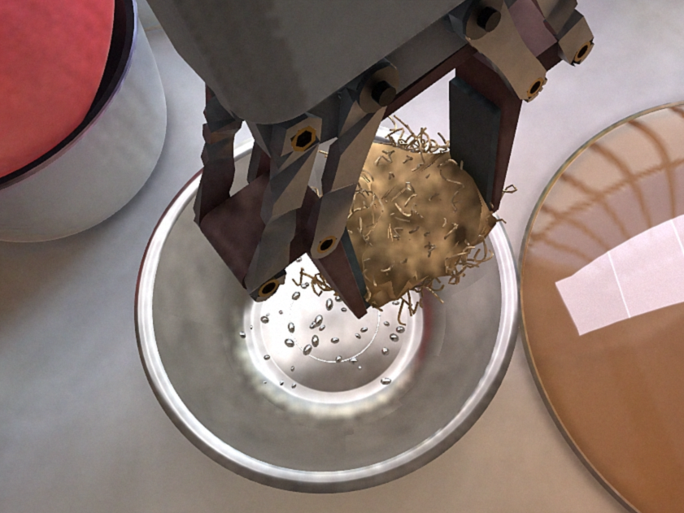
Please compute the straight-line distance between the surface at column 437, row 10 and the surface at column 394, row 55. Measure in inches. 0.7 inches
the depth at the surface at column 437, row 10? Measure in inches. 4.0 inches
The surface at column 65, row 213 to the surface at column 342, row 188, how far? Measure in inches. 11.4 inches
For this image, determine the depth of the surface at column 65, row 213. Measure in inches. 14.2 inches
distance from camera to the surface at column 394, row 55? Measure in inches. 4.6 inches
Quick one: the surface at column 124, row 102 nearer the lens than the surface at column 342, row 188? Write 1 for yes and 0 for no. 0
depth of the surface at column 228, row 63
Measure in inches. 3.4 inches
